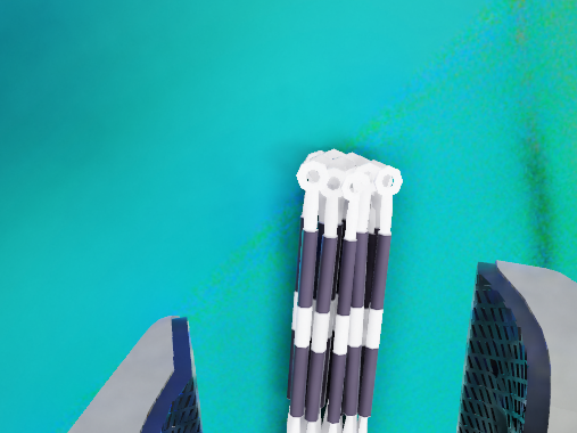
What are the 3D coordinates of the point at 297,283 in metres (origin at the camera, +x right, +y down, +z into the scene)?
(0.003, 0.020, 0.231)

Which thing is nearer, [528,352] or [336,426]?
[528,352]

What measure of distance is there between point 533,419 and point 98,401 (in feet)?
0.191

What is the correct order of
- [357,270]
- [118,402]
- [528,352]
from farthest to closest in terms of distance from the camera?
[357,270], [118,402], [528,352]

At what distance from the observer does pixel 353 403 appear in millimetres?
232

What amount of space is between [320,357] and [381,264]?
0.107 ft

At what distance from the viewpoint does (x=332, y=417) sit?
0.233 meters

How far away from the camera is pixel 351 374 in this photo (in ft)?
0.753

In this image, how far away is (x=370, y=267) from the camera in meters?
0.226

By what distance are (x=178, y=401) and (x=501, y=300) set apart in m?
0.047

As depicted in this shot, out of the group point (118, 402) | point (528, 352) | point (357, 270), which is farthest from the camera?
point (357, 270)

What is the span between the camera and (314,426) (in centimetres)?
23.5

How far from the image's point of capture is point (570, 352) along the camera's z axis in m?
0.086

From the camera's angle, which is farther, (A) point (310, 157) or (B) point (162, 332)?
(A) point (310, 157)

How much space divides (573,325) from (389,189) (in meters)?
0.128

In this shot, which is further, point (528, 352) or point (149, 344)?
point (149, 344)

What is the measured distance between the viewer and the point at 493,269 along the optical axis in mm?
100

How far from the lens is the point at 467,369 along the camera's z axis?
0.355 feet

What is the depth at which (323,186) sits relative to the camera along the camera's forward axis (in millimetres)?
212

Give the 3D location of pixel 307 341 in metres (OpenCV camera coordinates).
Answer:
(0.006, 0.036, 0.225)

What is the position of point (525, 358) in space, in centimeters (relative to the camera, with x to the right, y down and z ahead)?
(2.7, 1.6, 8.7)
